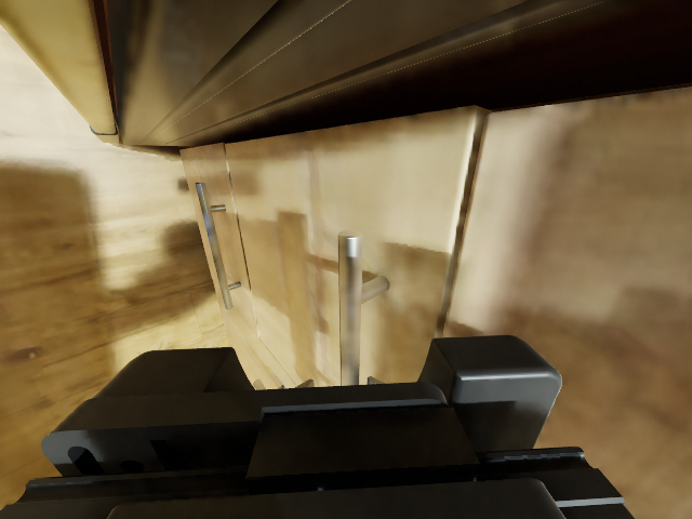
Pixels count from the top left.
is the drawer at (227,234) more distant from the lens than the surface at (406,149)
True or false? true
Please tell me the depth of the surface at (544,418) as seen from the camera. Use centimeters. 4.6 centimeters
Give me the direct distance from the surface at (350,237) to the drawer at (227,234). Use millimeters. 332 millimeters
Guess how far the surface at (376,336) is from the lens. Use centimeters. 16.0 centimeters
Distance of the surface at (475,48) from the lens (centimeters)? 7.1 centimeters
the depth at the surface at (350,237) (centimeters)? 10.5 centimeters
